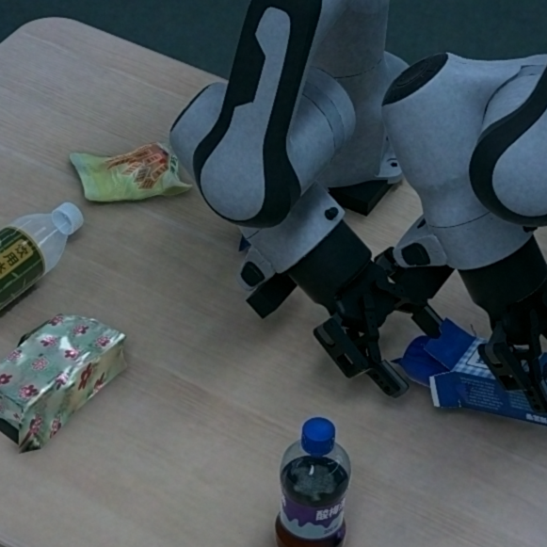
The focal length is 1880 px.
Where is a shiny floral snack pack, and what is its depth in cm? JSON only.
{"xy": [63, 384], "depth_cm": 178.5}
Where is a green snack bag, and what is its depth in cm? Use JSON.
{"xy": [98, 179], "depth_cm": 202.6}
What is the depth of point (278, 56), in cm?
156.9
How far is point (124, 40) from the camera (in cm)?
223.1
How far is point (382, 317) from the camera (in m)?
1.81
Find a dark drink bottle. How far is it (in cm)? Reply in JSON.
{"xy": [320, 486], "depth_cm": 159.6}
